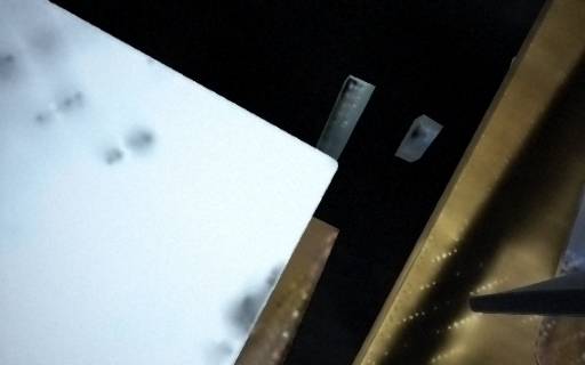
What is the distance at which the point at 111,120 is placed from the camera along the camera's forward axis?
1.233ft

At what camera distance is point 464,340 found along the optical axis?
0.627m

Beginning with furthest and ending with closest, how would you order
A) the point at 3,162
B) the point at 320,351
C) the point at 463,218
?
the point at 320,351 > the point at 463,218 > the point at 3,162

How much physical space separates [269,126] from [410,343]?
30.6 cm

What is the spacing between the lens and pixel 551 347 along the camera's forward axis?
0.619 m

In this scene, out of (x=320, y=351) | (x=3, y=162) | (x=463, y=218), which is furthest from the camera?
(x=320, y=351)

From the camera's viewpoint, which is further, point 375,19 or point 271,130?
point 375,19

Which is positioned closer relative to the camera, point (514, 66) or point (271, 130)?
point (271, 130)

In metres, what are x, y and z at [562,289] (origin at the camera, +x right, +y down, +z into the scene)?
(0.151, 0.060, 0.415)

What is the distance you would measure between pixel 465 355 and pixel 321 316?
755 millimetres

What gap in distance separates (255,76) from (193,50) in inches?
4.88

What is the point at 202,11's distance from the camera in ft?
4.555

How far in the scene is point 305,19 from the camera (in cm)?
141.5

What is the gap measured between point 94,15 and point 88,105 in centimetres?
105.3

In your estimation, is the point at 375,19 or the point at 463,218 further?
the point at 375,19

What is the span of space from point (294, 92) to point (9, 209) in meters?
1.058

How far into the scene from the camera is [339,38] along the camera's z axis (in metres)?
1.421

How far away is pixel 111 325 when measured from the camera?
0.371m

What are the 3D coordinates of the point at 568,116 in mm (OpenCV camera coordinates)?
(245, -58, 658)

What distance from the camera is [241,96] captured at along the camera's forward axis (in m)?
1.384

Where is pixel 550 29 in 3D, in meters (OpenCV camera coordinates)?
(0.230, -0.137, 0.663)

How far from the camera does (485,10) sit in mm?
1467
